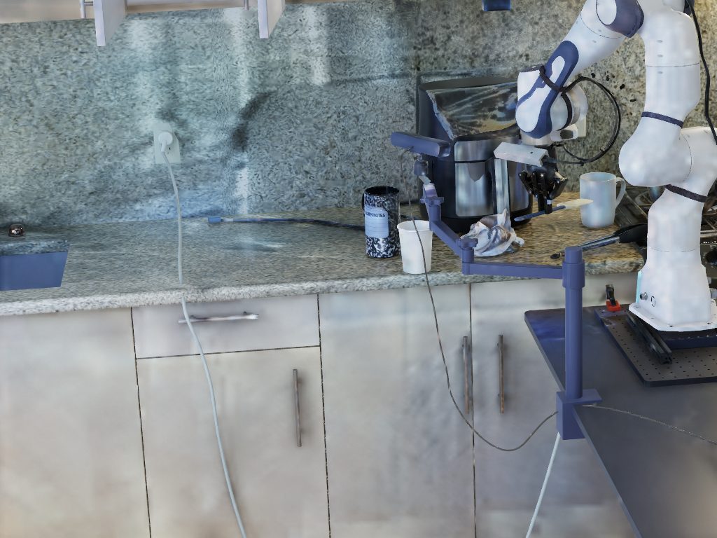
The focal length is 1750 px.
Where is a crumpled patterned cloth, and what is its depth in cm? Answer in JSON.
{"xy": [503, 235], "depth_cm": 416.6}
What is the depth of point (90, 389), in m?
4.128
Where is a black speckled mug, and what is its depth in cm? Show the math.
Pixel: (386, 237)
Endpoints: (379, 186), (382, 258)
Size in pixels = sqrt((382 - 379)^2 + (258 - 186)^2) = 72 px
Real size ≈ 17.8 cm
Distance = focal length * real size / size in pixels = 1750 * 17.8 / 72 = 432.6 cm
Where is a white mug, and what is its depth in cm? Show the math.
Pixel: (606, 199)
Endpoints: (602, 172), (602, 227)
Size in pixels = 227 - 172 = 55 px
Real size ≈ 14.6 cm
Distance = focal length * real size / size in pixels = 1750 * 14.6 / 55 = 464.5 cm
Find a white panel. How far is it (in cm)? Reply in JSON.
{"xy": [275, 7], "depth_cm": 395.3}
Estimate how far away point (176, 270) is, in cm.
418.2
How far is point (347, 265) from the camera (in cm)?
416.3
